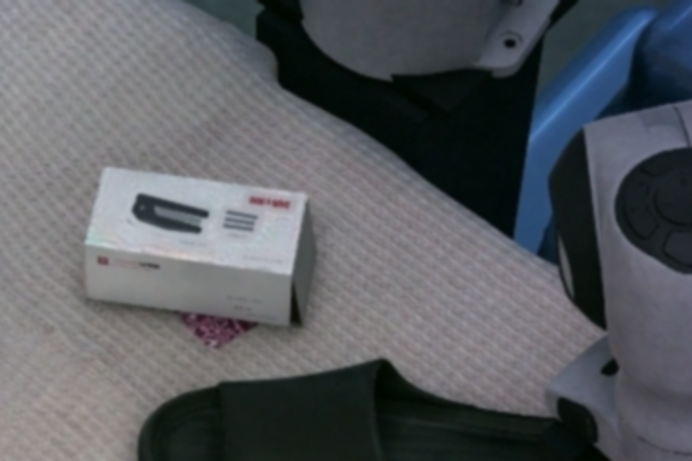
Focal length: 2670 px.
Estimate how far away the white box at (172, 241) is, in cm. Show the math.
Physical size ≈ 14.6 cm
Endpoints: (87, 229), (315, 263)
Size in the image = √((315 - 87)² + (263 - 229)²) = 231 px
Depth = focal length · physical size / size in the image = 2670 · 14.6 / 231 = 168.8 cm
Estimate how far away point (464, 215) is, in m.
1.691
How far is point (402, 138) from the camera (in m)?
1.765
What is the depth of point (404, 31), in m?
1.720
